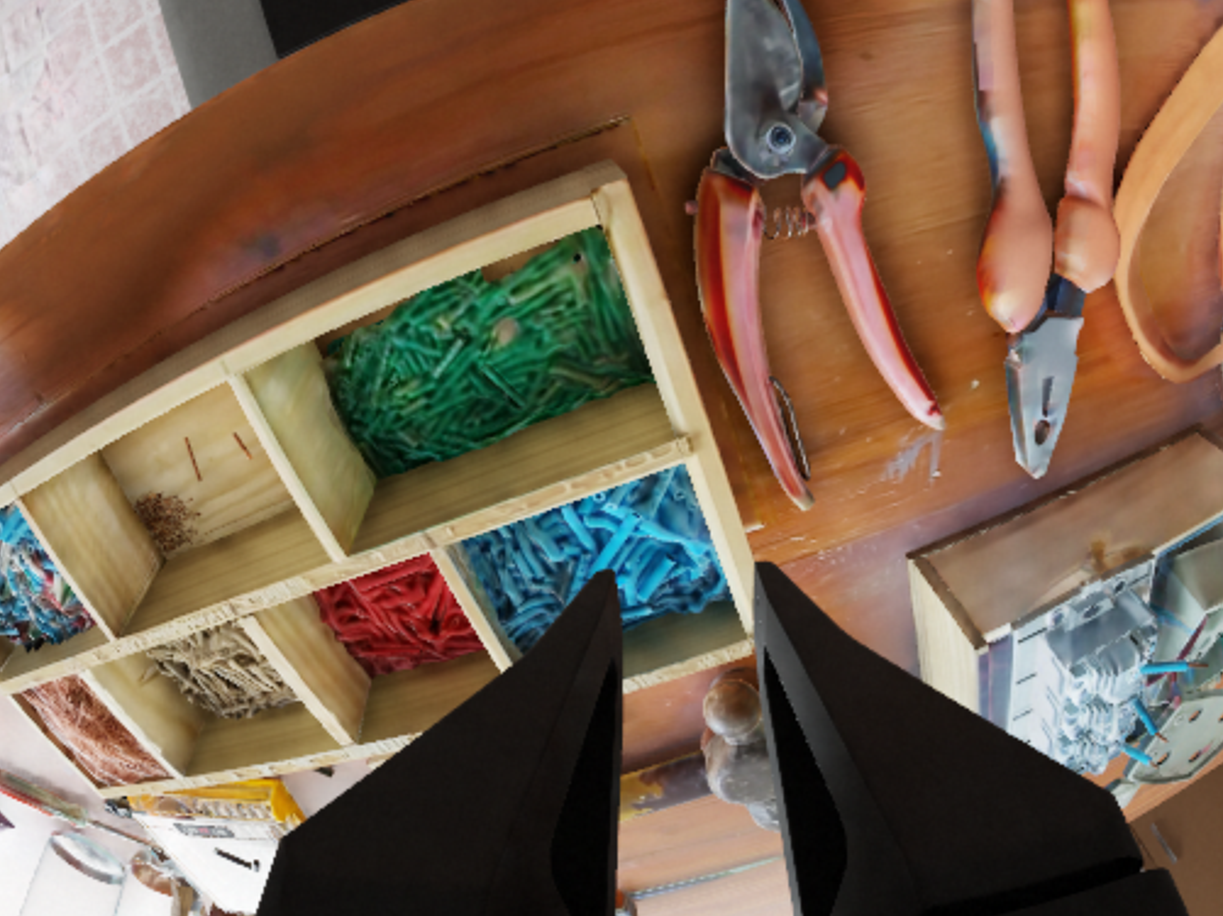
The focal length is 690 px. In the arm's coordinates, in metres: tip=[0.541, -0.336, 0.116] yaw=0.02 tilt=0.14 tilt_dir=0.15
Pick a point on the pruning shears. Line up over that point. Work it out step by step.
Pruning shears: pixel (760, 133)
Spot straight below the gripper: (632, 384)
Error right in the image ≈ 0.041 m
Error up in the image ≈ 0.068 m
Image right, in the arm's axes = (cos(yaw), sin(yaw)) = (cos(0.02), sin(0.02)) = (1.000, 0.020)
Image up, in the arm's axes = (-sin(yaw), cos(yaw)) = (-0.020, 1.000)
Move = error right * image right + error up * image up = 0.041 * (1.000, 0.020) + 0.068 * (-0.020, 1.000) = (0.040, 0.069) m
Target = tip + move = (0.541, -0.336) + (0.040, 0.069) = (0.581, -0.267) m
Length of the move = sqrt(0.040^2 + 0.069^2) = 0.080 m
Lined up before moving (within 0.02 m)? 0.080 >= 0.02, so no
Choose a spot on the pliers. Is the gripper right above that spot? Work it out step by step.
Pliers: pixel (1085, 267)
Spot straight below the gripper: (632, 384)
Error right in the image ≈ 0.153 m
Error up in the image ≈ 0.029 m
Image right, in the arm's axes = (cos(yaw), sin(yaw)) = (cos(0.02), sin(0.02)) = (1.000, 0.020)
Image up, in the arm's axes = (-sin(yaw), cos(yaw)) = (-0.020, 1.000)
Move = error right * image right + error up * image up = 0.153 * (1.000, 0.020) + 0.029 * (-0.020, 1.000) = (0.152, 0.032) m
Target = tip + move = (0.541, -0.336) + (0.152, 0.032) = (0.693, -0.304) m
Length of the move = sqrt(0.152^2 + 0.032^2) = 0.155 m
Lined up (within 0.02 m)? 0.155 >= 0.02, so no
